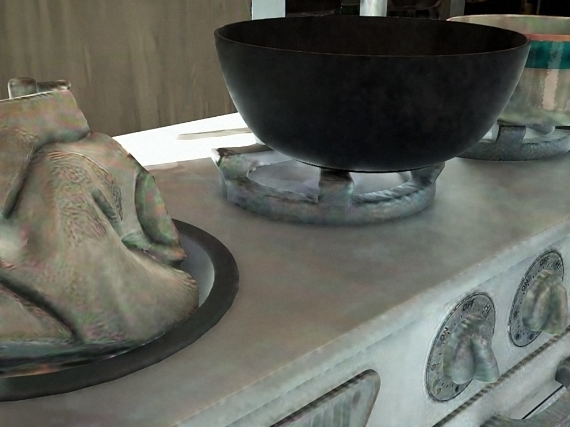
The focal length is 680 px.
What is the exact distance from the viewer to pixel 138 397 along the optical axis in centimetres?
22.1

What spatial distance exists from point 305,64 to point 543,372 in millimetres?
253

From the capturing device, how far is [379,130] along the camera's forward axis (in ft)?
1.034

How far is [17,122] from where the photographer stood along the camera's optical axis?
0.906 ft

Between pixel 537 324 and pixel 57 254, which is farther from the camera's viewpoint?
pixel 537 324

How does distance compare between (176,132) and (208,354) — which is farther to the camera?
(176,132)

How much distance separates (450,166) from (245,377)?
26.6 centimetres

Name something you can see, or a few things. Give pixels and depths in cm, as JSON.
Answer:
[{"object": "sink basin", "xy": [221, 270], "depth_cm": 30.1}, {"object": "black bowl", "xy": [310, 100], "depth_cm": 31.3}]

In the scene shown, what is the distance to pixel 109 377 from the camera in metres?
0.228

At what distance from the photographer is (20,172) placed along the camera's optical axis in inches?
10.35

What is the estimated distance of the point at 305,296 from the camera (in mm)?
284

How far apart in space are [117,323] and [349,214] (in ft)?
0.506

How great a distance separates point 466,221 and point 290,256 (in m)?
0.105

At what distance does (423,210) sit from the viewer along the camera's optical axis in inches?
14.82

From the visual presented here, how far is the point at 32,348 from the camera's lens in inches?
8.88

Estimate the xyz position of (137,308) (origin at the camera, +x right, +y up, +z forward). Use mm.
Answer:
(-53, -35, 245)

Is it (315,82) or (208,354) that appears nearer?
(208,354)

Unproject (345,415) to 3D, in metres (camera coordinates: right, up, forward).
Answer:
(0.025, -0.084, 0.281)
